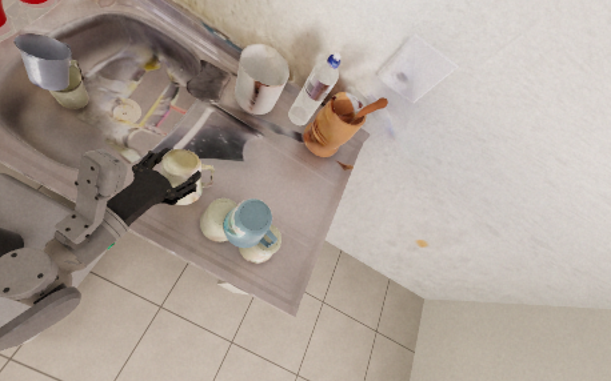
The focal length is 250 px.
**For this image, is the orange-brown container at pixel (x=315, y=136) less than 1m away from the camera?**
yes

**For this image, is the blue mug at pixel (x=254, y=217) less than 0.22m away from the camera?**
no

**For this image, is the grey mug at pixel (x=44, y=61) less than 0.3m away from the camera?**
no

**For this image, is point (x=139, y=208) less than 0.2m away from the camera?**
no

